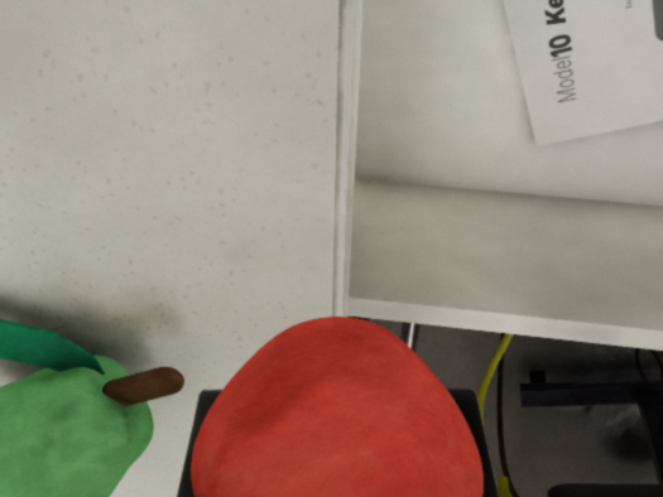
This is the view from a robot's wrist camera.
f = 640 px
From where the camera stands, is the green toy at pixel x=37, y=468 or the red toy at pixel x=283, y=467 closer? Tell me briefly.
It's the red toy.
From where the camera stands, is the spot at pixel x=153, y=71 or the spot at pixel x=572, y=444 closer? Tell me briefly.
It's the spot at pixel x=153, y=71.
From where the camera stands, is the spot at pixel x=448, y=57 or the spot at pixel x=126, y=462 closer? Tell me briefly.
It's the spot at pixel x=126, y=462.
how far away is the spot at pixel x=19, y=443 from the camera in this shot
Round it. Tell me briefly.
Close to 8 inches.
How far apart, point to point, are the red toy at pixel x=283, y=467 and the green toy at pixel x=37, y=468? Round it. Tell me briefly.
About 5 inches, straight-line.
Give the depth of the spot at pixel x=113, y=256 relative to the camera. Round it. Tell me briefly.
It's 8 inches away.
